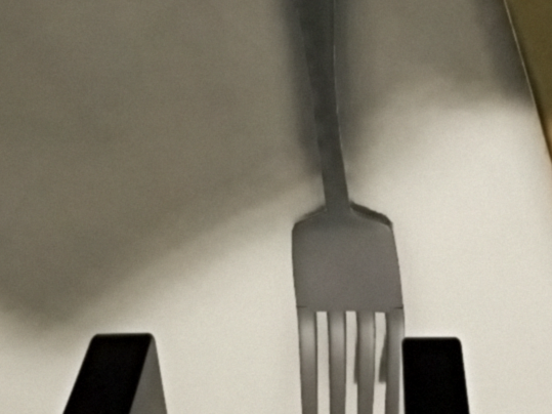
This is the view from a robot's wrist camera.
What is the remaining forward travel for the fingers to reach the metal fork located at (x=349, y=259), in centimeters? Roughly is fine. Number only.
8
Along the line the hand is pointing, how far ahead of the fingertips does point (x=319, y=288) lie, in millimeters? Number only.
85
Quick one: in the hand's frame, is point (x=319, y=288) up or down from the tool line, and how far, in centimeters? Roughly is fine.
down: 6
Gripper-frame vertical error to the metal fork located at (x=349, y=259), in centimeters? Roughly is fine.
down: 5
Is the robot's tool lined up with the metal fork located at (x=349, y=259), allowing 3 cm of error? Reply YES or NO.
NO
